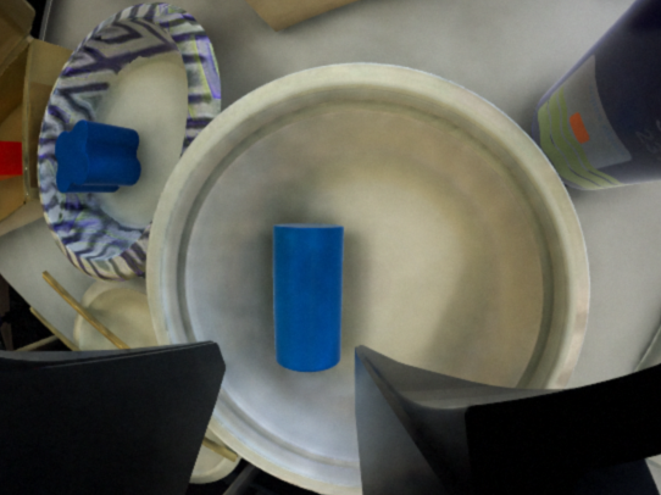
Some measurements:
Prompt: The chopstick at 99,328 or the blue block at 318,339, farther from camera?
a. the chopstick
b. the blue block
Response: a

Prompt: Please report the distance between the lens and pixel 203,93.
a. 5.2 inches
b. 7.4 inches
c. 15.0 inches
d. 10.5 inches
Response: a

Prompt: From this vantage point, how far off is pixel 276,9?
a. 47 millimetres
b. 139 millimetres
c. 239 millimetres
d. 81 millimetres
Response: b

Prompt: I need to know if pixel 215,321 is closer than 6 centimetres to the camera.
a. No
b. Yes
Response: a

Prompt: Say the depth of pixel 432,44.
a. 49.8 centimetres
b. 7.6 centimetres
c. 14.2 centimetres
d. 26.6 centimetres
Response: c

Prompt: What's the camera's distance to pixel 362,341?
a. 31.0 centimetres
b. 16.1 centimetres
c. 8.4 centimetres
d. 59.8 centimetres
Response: b

